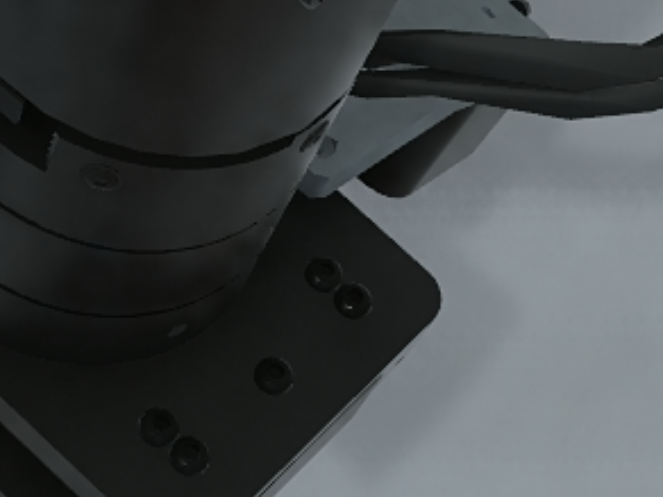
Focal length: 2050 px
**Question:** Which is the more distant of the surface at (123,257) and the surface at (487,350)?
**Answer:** the surface at (487,350)

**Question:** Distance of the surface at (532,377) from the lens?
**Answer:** 515 millimeters

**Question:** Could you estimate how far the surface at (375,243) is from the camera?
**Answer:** 316 millimeters

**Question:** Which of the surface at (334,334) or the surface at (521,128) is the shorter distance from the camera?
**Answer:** the surface at (334,334)

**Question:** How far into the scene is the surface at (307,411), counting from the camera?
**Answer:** 298 millimeters

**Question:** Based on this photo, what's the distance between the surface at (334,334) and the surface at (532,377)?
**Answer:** 215 millimeters

